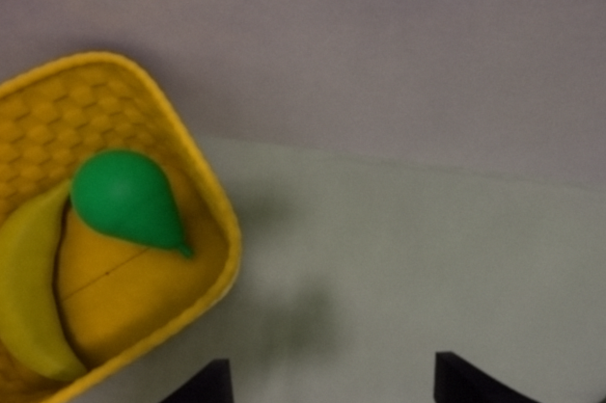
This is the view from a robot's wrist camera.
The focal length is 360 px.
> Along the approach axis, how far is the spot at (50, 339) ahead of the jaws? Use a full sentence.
The along-axis distance from the fingertips to the spot at (50, 339) works out to 9.9 centimeters.
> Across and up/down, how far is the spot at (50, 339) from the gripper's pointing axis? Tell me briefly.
Move 19.0 centimeters to the left and 3.8 centimeters down.
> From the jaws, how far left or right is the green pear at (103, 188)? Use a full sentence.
The lateral move that lines the hand up with the green pear is 14.4 centimeters to the left.
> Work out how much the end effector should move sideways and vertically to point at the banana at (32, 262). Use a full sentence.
Before approaching the banana, the arm must first move 21.1 centimeters to the left and 1.1 centimeters up.
